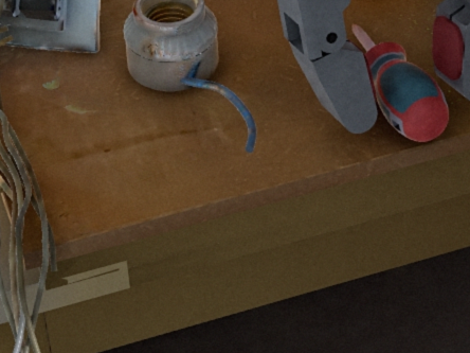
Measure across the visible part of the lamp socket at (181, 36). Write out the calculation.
Physical size ≈ 5.1 cm
Edge pixels: (125, 40), (216, 35)
Apparent size = sqrt((216 - 125)^2 + (40 - 35)^2) = 91 px
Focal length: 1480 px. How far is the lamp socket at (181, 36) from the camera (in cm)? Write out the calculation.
Distance = focal length * physical size / apparent size = 1480 * 5.1 / 91 = 82.9 cm
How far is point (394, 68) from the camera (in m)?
0.78
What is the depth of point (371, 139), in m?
0.79
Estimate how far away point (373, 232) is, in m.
0.88
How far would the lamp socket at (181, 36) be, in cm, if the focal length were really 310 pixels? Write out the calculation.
Distance = focal length * physical size / apparent size = 310 * 5.1 / 91 = 17.4 cm
